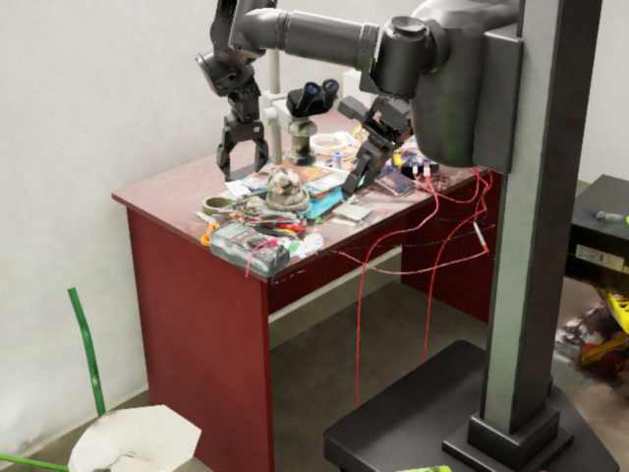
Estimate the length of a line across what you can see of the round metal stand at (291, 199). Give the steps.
Actual span ≈ 10.9 cm
Edge pixels: (266, 204), (310, 197)
Apparent span = sqrt((310 - 266)^2 + (204 - 197)^2) = 45 px
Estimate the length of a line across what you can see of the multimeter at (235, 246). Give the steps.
Actual span ≈ 19.1 cm
Edge pixels: (209, 235), (285, 267)
Apparent span = sqrt((285 - 209)^2 + (267 - 235)^2) = 82 px
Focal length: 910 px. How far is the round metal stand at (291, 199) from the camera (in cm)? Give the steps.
Distance = focal length * actual span / apparent span = 910 * 10.9 / 45 = 220.4 cm
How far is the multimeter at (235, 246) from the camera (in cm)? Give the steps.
Distance = focal length * actual span / apparent span = 910 * 19.1 / 82 = 212.0 cm
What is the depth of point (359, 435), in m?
2.284
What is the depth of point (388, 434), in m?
2.286
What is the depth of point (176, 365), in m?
2.516
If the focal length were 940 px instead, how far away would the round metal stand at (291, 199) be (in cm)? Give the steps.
Distance = focal length * actual span / apparent span = 940 * 10.9 / 45 = 227.7 cm
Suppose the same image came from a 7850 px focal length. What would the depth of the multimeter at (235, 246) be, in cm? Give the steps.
Distance = focal length * actual span / apparent span = 7850 * 19.1 / 82 = 1828.5 cm
